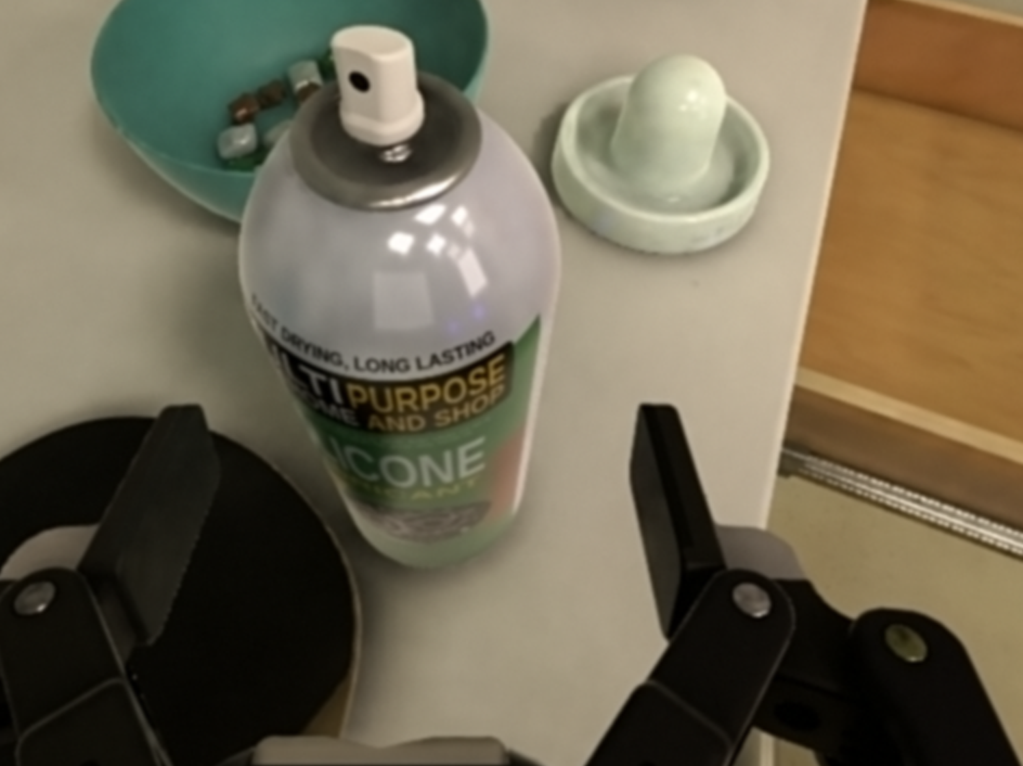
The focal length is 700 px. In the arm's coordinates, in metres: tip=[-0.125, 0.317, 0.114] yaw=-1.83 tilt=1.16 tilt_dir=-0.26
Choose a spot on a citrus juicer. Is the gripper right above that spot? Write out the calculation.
Citrus juicer: at (674, 173)
Spot straight below the gripper: (446, 536)
Gap right in the picture ≈ 0.100 m
Gap up in the picture ≈ 0.155 m
Picture right, in the arm's axes = (cos(yaw), sin(yaw)) = (cos(-1.83), sin(-1.83)) = (-0.256, -0.967)
Picture up, in the arm's axes = (-sin(yaw), cos(yaw)) = (0.967, -0.256)
Move = gap right × picture right + gap up × picture up = 0.100 × (-0.256, -0.967) + 0.155 × (0.967, -0.256) = (0.124, -0.136) m
New position = tip + move = (-0.125, 0.317) + (0.124, -0.136) = (-0.001, 0.181) m
Length of the move = √(0.124² + (-0.136)²) = 0.184 m
Lined up (within 0.02 m)? 0.184 ≥ 0.02, so no
